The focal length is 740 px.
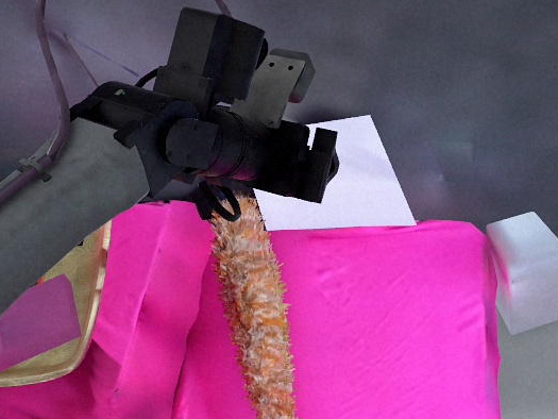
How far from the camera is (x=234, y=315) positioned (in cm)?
97.7

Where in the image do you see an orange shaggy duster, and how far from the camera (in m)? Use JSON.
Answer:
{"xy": [256, 287], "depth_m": 0.982}

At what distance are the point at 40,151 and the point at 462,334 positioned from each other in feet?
1.984

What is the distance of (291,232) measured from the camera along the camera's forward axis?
1075 millimetres

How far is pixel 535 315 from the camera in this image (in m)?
1.033

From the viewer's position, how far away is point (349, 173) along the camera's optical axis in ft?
3.291

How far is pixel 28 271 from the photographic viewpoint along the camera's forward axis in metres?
0.459

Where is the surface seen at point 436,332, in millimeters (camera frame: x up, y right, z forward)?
(-154, 198, 927)

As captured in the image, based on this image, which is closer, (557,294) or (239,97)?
(239,97)

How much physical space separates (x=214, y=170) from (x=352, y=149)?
16.07 inches

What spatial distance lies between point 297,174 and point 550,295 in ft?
1.661

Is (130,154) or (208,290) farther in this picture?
(208,290)

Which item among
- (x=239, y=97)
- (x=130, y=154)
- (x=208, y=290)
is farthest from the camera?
(x=208, y=290)

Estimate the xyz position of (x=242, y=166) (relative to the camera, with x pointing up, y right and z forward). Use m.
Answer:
(0.037, -0.031, 0.629)

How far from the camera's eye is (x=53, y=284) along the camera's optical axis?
94.7 cm

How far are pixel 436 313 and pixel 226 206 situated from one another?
0.328 m

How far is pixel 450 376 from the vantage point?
2.915 feet

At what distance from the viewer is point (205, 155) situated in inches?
21.81
